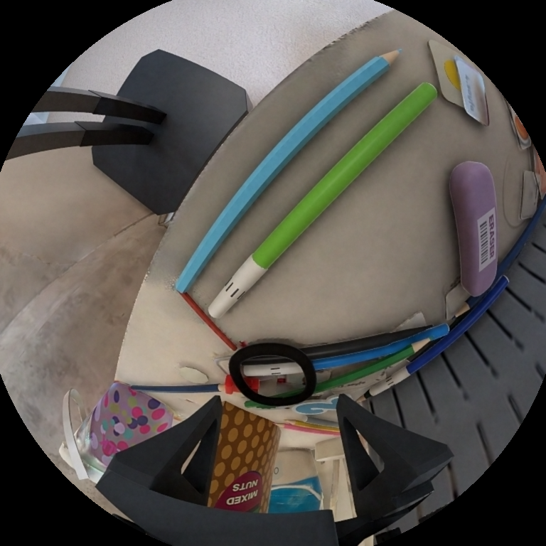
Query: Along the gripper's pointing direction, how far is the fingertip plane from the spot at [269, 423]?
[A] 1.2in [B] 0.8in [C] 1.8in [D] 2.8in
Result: [D]
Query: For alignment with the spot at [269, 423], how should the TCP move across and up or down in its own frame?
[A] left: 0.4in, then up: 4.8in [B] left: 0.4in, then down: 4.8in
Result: [B]
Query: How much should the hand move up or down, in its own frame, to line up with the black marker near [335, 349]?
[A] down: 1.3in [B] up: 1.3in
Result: [B]
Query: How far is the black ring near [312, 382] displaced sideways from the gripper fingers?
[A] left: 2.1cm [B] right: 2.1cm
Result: [B]
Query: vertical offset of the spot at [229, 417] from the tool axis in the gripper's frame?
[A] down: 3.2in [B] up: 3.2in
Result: [A]
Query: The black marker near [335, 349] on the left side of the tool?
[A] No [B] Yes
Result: [A]
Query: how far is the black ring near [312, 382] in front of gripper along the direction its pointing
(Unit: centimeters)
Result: 1.3cm.
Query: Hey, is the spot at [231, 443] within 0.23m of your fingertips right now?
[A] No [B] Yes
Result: [B]
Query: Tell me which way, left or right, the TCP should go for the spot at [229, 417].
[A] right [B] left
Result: [B]
